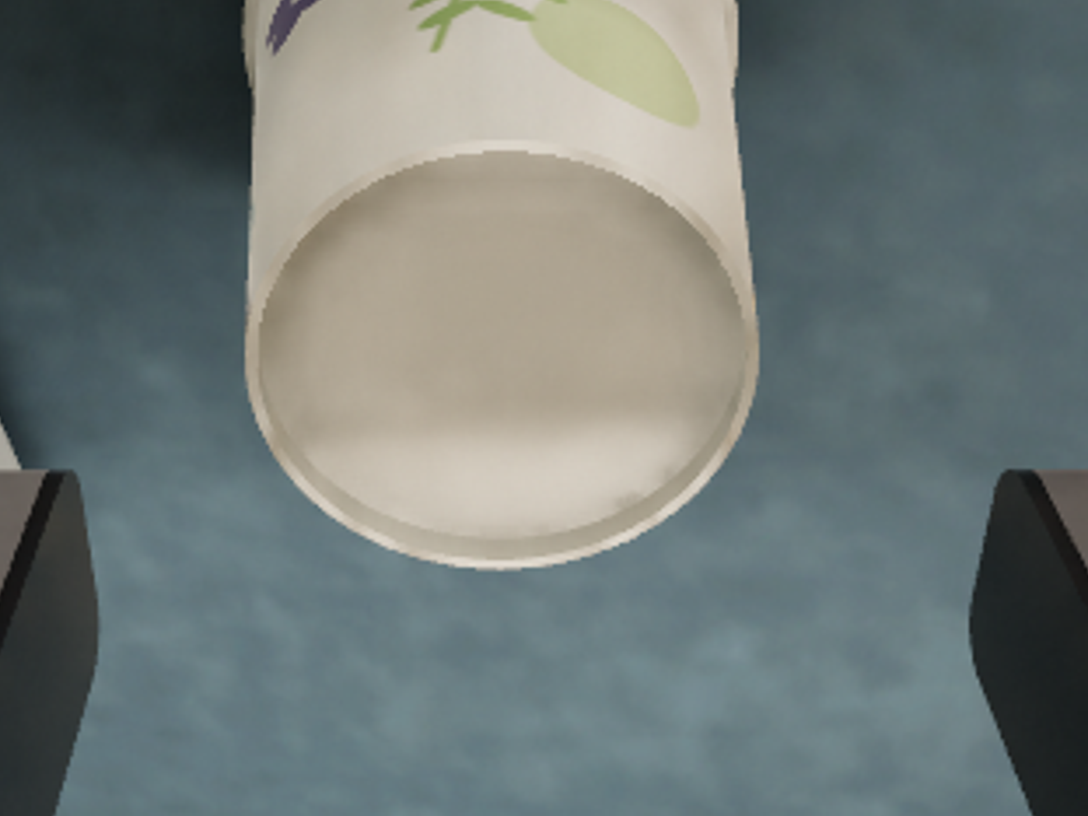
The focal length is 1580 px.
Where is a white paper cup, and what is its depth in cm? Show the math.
Pixel: (404, 222)
Endpoints: (251, 182), (740, 182)
Span in the image = 740 - 251 = 489 px
Real span ≈ 5.2 cm
Depth = focal length · real span / span in the image = 1580 · 5.2 / 489 = 16.8 cm
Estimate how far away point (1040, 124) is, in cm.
24.0
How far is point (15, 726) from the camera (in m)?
0.116
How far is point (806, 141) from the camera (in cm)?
24.1
